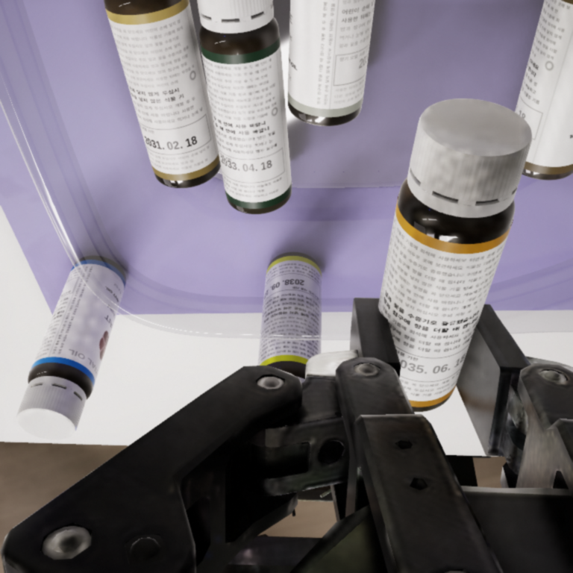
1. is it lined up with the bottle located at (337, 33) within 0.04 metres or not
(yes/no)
no
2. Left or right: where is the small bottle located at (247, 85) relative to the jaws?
left
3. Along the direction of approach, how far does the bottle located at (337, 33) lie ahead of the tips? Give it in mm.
37 millimetres
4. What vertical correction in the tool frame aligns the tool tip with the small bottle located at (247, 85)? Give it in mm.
up: 60 millimetres
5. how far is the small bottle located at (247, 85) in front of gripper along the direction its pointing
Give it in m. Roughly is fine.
0.04 metres
